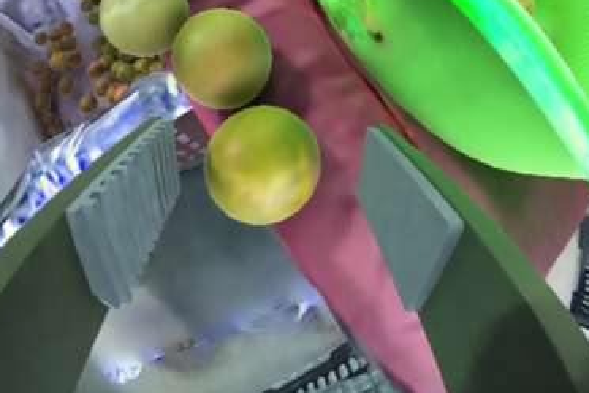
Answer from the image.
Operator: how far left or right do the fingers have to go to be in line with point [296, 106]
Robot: 10 millimetres to the right.
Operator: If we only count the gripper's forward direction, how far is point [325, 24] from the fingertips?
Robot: 66 millimetres.
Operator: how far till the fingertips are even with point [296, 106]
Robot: 26 millimetres.
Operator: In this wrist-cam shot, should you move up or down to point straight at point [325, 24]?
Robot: Up.
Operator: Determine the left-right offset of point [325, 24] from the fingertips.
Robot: 27 millimetres to the right.
